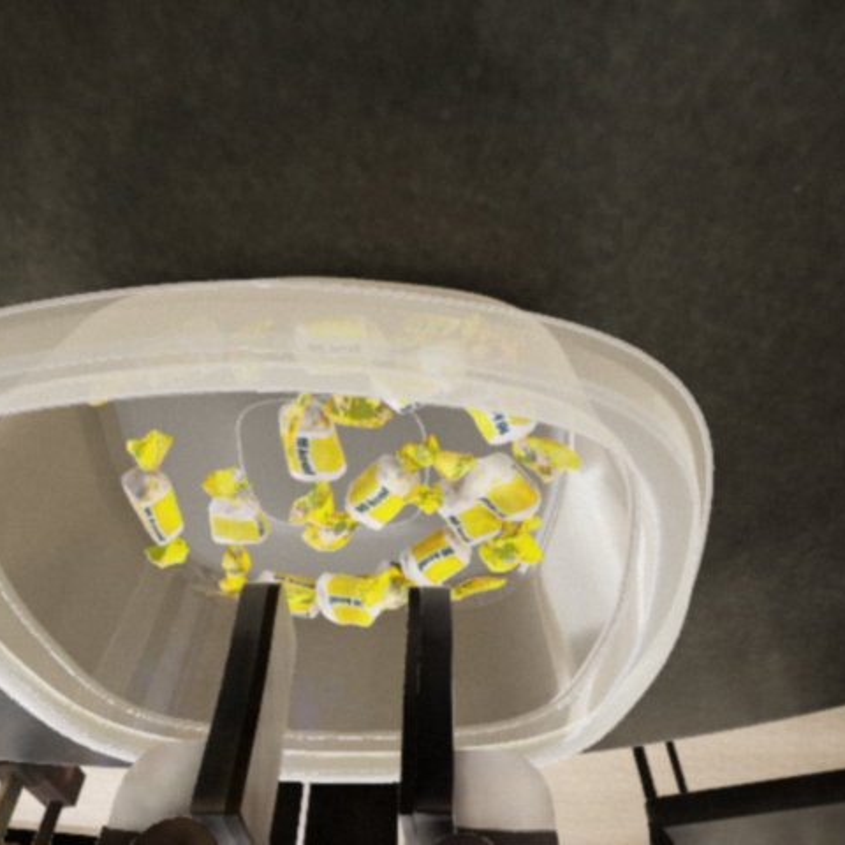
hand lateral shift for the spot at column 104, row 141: left: 5cm
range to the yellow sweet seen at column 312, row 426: 18cm
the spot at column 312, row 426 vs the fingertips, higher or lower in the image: higher
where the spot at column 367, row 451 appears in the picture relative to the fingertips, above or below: above
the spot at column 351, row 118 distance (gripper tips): 10cm
